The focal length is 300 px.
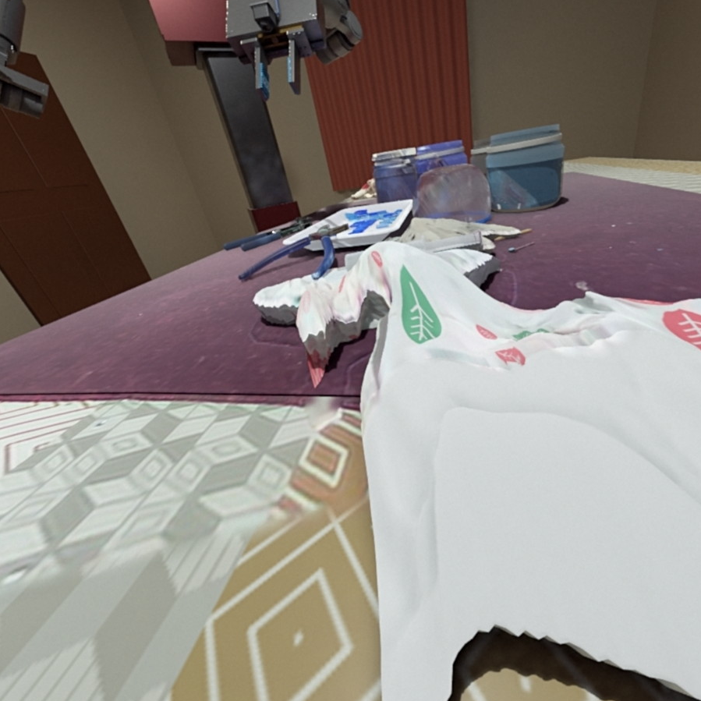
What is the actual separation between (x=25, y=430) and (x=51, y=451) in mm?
37

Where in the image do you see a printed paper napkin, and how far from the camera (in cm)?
[563,508], 6.8 cm

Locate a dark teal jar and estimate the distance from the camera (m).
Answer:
[538, 154], 0.320 m

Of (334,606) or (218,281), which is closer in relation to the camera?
(334,606)

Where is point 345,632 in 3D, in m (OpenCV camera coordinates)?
(0.002, 0.062, 0.086)

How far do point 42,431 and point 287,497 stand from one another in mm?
152

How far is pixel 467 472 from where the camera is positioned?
0.078 metres

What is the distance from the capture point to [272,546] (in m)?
0.108

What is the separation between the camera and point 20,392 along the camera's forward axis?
0.783 ft

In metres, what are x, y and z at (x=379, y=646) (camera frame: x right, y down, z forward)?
(0.010, 0.063, 0.082)

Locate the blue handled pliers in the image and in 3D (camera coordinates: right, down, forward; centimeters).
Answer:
(327,243), at (-1.7, -13.1, 33.5)

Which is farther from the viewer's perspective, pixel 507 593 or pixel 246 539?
pixel 246 539

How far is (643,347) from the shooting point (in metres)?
0.098

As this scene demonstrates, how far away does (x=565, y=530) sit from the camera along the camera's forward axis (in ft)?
0.216

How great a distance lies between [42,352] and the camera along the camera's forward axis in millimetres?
295

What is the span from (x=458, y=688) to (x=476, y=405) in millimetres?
61

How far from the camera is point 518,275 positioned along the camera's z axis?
0.210 m

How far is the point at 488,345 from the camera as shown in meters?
0.135

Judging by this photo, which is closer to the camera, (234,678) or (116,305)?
(234,678)

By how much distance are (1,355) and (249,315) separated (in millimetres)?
208
